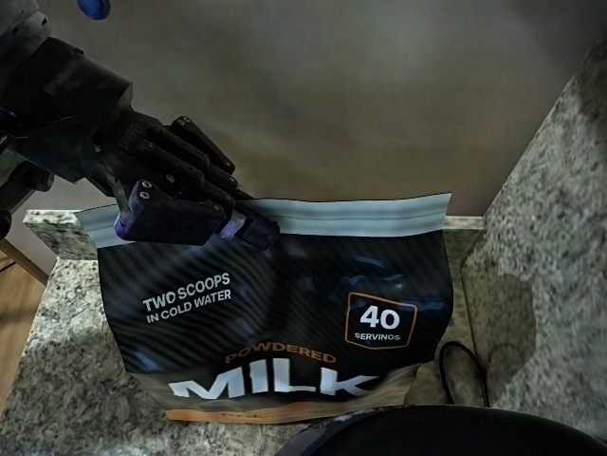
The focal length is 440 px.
Give me the depth of the point at [516, 165]. Report lengths in mm. -> 469mm or so.
How much more distant from the viewpoint is the point at [467, 157] than the point at [361, 351]? Report lengths in mm. -> My estimate is 91mm.
Estimate the camera's range to the point at [554, 133]. Report lengths in mm. -> Around 396mm.
